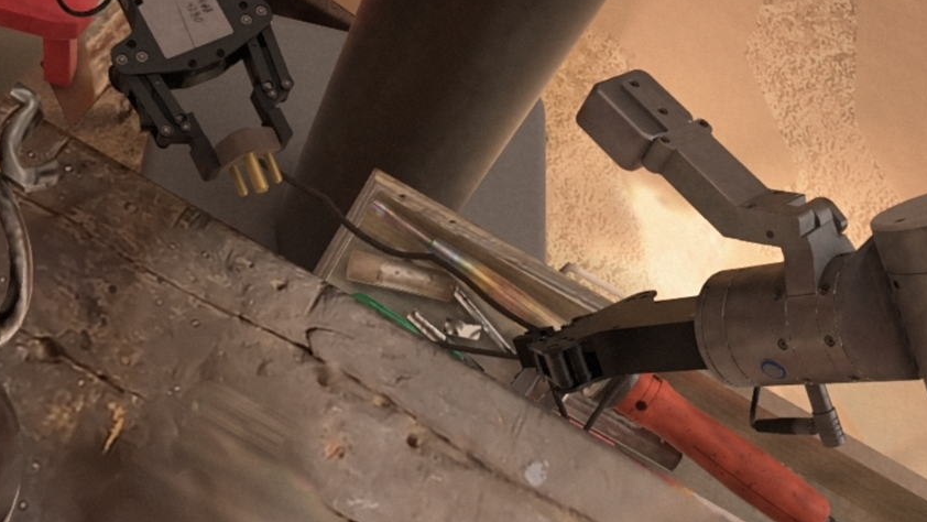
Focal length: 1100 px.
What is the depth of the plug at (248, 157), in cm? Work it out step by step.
Real size: about 3.3 cm
Opposite edges: (242, 127), (257, 192)
Size in pixels = sqrt((257 - 242)^2 + (192 - 127)^2) = 67 px
Depth = focal length * real size / size in pixels = 1100 * 3.3 / 67 = 54.2 cm
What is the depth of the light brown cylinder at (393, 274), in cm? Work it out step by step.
Real size: about 7.2 cm
Opposite edges: (348, 264), (455, 288)
Size in pixels = sqrt((455 - 348)^2 + (288 - 264)^2) = 110 px
Depth = focal length * real size / size in pixels = 1100 * 7.2 / 110 = 72.0 cm
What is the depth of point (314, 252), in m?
1.11
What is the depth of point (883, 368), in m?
0.46
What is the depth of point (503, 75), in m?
0.81
